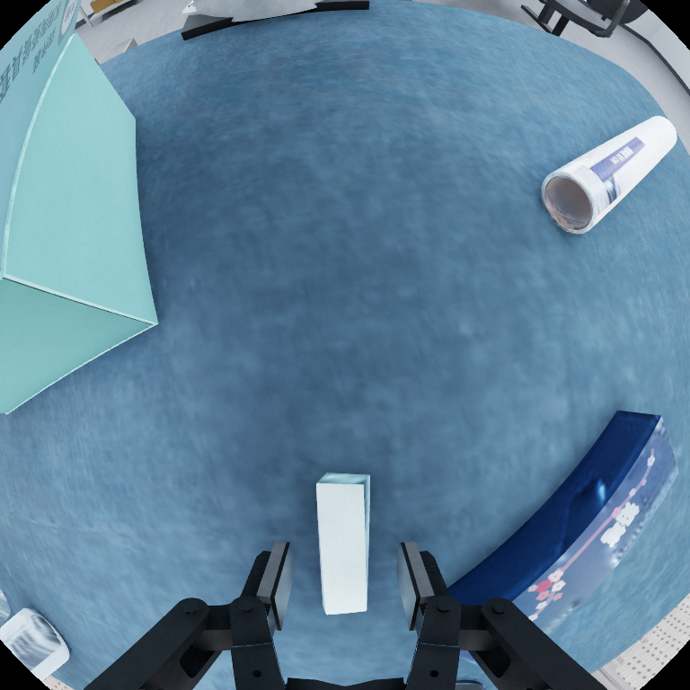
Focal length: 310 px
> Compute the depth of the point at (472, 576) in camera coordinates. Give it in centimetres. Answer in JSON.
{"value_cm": 12.1}
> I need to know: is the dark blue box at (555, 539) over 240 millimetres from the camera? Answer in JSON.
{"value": false}
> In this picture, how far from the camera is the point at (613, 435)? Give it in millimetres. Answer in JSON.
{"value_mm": 124}
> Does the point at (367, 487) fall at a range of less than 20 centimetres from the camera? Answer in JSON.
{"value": true}
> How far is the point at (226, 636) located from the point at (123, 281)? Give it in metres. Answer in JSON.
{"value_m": 0.143}
